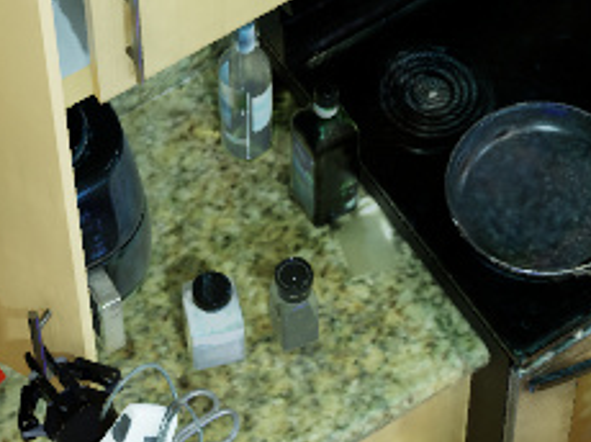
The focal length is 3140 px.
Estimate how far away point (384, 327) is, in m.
4.38
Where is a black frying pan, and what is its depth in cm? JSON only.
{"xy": [571, 204], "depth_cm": 441.1}
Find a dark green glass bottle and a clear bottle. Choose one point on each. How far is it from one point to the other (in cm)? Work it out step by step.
Dark green glass bottle: pixel (330, 183), depth ≈ 437.2 cm
Clear bottle: pixel (240, 132), depth ≈ 446.2 cm
Gap across the image ≈ 14.2 cm
Depth gap = 446.2 − 437.2 = 9.0 cm
Total distance = √(gap across the image² + depth gap²) = √(14.2² + 9.0²) = 16.8 cm
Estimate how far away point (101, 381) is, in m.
3.52
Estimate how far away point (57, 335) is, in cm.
353.0
